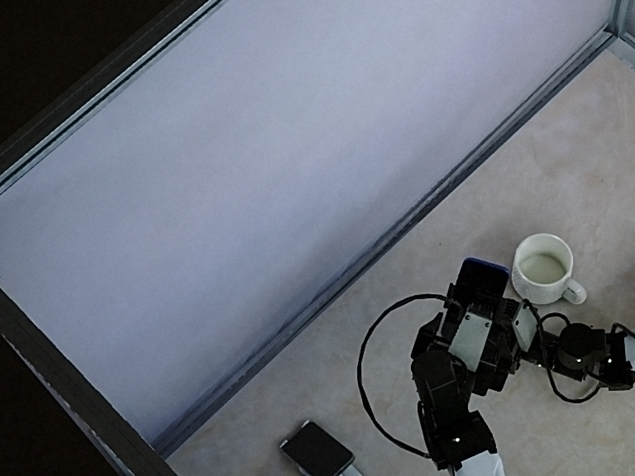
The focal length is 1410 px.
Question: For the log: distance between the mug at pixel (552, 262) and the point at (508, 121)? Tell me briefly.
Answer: 0.30 m or so.

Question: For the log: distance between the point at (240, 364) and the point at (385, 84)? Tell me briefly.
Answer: 0.62 m or so.

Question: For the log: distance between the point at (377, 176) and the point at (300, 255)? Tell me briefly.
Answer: 0.18 m or so.

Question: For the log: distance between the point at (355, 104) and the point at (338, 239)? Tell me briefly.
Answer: 0.38 m or so.

